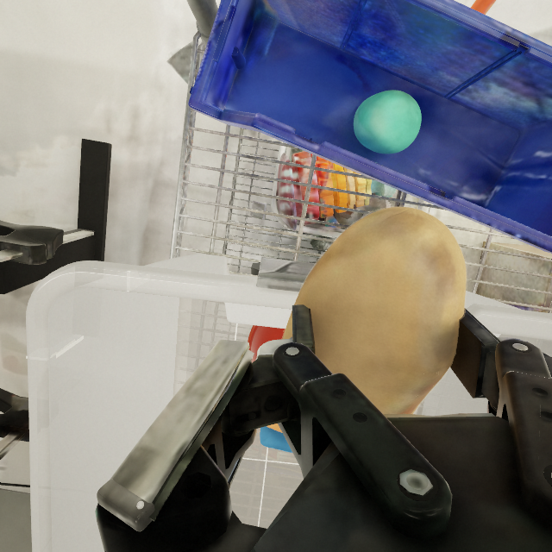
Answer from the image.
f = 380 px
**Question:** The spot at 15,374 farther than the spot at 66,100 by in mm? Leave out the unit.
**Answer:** 200

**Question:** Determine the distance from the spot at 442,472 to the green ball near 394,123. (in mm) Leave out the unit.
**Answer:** 362

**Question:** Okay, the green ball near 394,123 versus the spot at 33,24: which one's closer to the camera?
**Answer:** green ball near 394,123

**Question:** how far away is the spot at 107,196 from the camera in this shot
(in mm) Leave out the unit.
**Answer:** 1101

